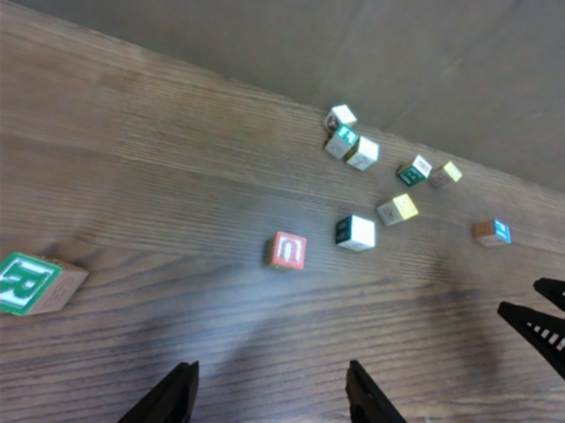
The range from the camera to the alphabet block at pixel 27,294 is 11.5 cm.
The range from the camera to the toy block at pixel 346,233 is 21.2 cm.
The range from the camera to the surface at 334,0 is 19.9 cm.
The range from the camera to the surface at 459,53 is 23.2 cm.
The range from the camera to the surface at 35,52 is 19.9 cm.
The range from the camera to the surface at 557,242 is 39.1 cm.
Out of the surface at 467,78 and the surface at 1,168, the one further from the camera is the surface at 467,78.
